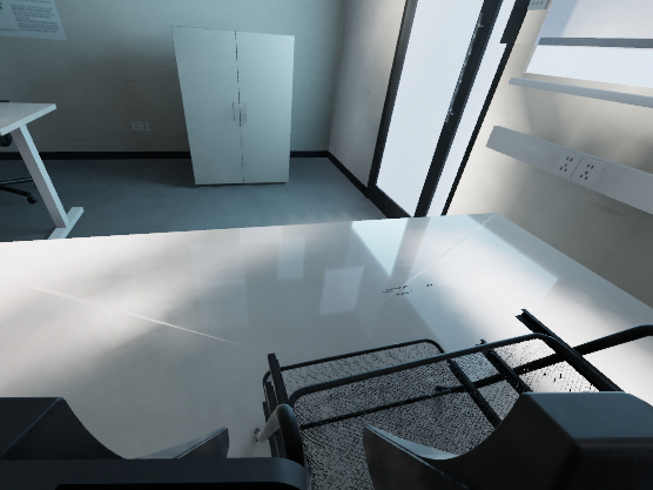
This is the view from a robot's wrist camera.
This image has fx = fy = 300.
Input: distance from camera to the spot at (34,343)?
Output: 44.1 centimetres
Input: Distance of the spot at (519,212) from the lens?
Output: 156.7 centimetres
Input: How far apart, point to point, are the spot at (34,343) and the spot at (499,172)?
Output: 189.6 centimetres
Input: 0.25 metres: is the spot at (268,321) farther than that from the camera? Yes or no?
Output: yes
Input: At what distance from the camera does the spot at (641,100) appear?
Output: 113.3 centimetres
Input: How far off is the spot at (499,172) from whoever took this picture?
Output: 167.0 centimetres
